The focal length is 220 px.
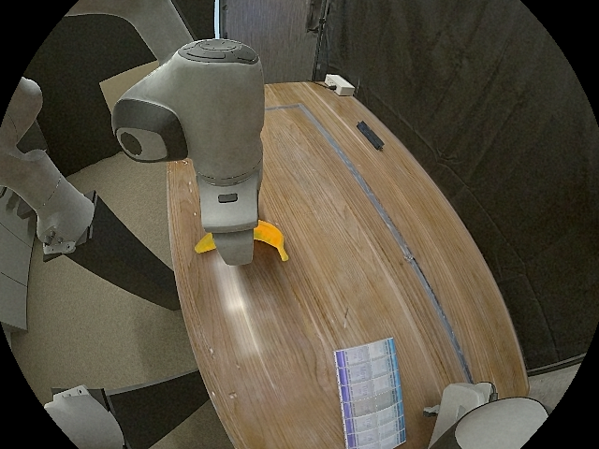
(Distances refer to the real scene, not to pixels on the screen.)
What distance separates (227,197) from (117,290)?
1.461 meters

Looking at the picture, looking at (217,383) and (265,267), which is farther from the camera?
(265,267)

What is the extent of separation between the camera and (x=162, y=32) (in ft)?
0.494

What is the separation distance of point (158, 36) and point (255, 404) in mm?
546

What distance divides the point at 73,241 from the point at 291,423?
2.010 feet

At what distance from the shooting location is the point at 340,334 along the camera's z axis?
13.42 inches

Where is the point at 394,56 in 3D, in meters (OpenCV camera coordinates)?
(0.312, -0.551, 0.513)

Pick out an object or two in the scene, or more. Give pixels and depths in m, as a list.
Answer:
- small dark bar (375, 144): 0.609 m
- white power outlet box (334, 82): 0.770 m
- yellow banana (270, 237): 0.391 m

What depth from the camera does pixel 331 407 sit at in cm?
27.0

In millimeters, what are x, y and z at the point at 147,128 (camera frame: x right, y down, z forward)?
(-135, -85, 147)

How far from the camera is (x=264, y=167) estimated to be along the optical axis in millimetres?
513

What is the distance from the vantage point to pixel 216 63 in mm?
120

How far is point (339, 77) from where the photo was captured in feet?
2.641

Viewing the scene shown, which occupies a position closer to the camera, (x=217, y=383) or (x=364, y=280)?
(x=217, y=383)

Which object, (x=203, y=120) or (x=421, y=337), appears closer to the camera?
(x=203, y=120)

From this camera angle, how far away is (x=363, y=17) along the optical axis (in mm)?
512

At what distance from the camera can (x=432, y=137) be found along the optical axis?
53.1 centimetres

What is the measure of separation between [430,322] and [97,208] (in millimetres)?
857
